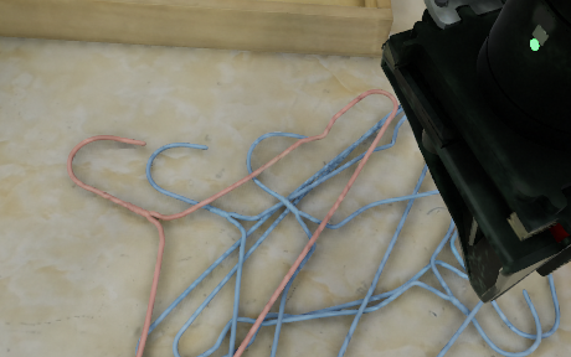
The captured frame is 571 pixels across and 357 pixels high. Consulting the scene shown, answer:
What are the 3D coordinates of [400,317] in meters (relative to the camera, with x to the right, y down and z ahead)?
(0.089, 0.108, 0.432)

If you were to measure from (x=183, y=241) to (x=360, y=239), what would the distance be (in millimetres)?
143

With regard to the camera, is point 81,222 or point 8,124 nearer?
point 81,222

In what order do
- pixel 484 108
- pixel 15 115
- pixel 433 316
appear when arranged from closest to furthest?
1. pixel 484 108
2. pixel 433 316
3. pixel 15 115

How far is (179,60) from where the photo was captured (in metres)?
0.554

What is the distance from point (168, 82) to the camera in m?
0.539

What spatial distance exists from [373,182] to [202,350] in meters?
0.199

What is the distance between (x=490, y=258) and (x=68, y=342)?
0.309m

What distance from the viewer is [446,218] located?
1.573 ft

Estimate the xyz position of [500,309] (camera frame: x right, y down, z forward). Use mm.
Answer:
(172, 104, 439)

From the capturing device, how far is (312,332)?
0.423 meters

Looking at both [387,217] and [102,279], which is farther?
[387,217]

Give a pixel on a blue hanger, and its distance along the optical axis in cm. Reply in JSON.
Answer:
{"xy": [402, 289], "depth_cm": 43.3}

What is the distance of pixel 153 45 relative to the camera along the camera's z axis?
0.560m

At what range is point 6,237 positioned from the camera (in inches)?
17.77

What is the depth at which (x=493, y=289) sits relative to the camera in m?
0.240

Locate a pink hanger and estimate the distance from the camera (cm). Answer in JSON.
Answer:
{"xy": [144, 213], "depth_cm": 44.9}

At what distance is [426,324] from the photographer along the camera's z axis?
16.94 inches

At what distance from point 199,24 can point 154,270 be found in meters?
0.234
